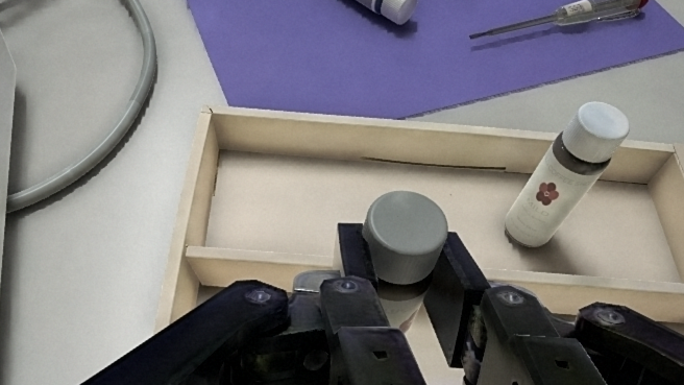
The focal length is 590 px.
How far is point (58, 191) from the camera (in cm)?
29.6
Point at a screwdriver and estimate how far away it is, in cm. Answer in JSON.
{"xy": [632, 2], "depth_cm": 39.6}
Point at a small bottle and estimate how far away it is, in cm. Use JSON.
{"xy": [595, 148], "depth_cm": 23.2}
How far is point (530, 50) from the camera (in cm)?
38.0
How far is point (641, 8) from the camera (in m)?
0.413
